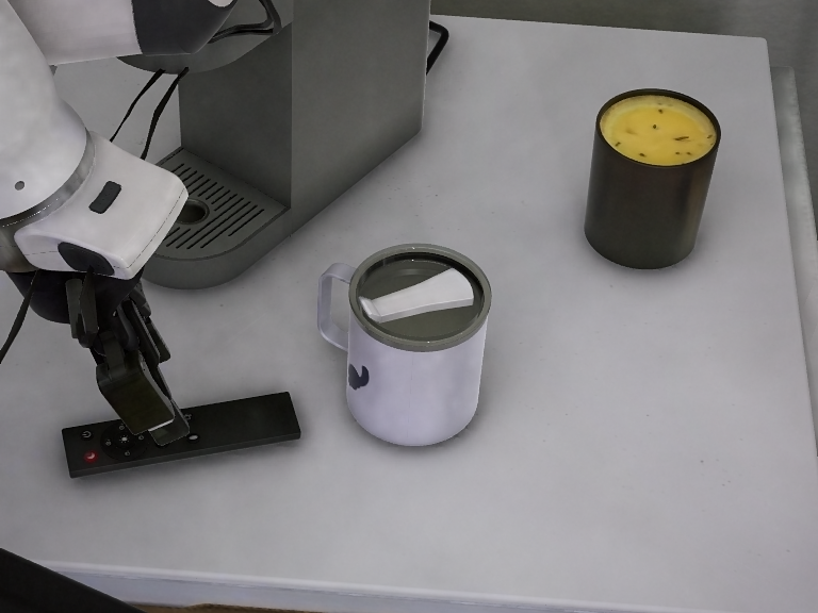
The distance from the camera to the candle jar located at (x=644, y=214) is 133 cm.
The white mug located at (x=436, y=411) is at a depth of 122 cm.
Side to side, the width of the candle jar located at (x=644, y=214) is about 8 cm.
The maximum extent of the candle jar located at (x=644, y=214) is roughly 13 cm.
